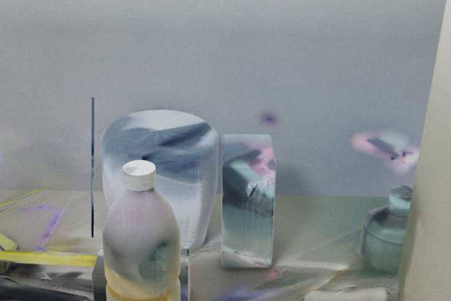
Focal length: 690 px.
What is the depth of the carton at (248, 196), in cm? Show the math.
Physical size ≈ 17.2 cm
Opposite edges: (248, 134), (248, 267)
Apparent size = 267 − 134 = 133 px
Distance = focal length × physical size / apparent size = 690 × 17.2 / 133 = 89.2 cm
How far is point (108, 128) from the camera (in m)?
0.886
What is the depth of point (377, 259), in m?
0.894
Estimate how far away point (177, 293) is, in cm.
68.9
